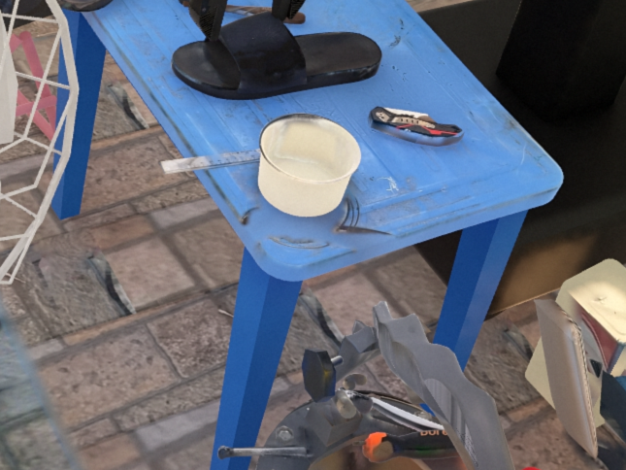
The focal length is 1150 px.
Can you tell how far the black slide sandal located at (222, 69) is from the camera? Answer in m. 1.46 metres
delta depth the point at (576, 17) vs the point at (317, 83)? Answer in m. 0.32 metres
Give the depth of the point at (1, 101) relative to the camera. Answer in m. 0.71 metres
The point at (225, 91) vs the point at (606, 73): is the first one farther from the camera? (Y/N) N
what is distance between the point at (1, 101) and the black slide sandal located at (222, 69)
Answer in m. 0.77 metres
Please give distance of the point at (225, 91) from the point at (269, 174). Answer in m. 0.19 metres
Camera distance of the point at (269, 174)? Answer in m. 1.29 metres
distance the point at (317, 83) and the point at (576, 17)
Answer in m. 0.53 metres
